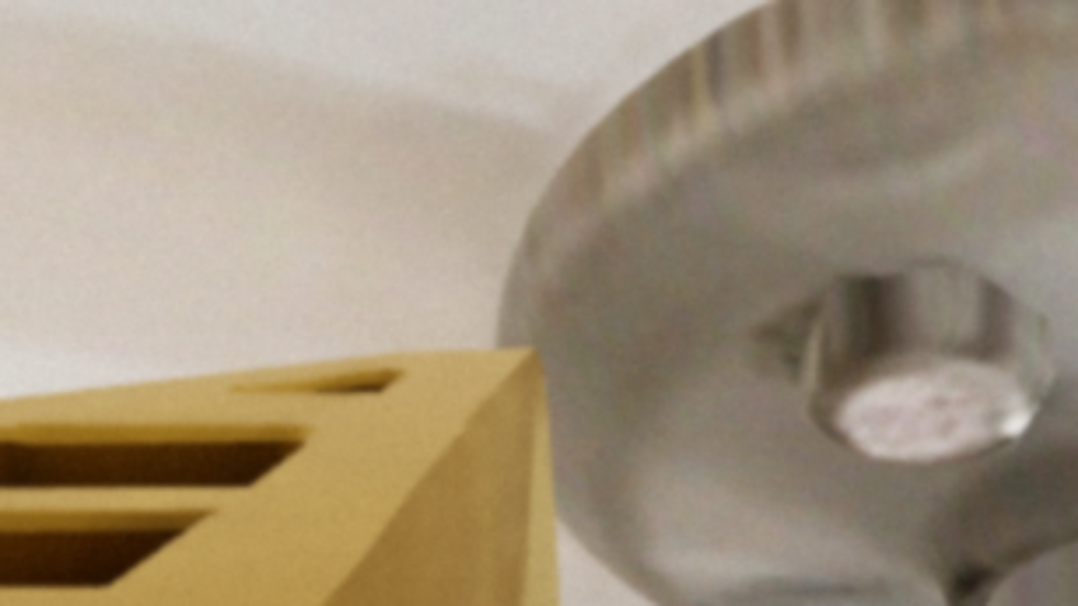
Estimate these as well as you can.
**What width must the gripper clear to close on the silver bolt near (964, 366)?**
1.1 centimeters.

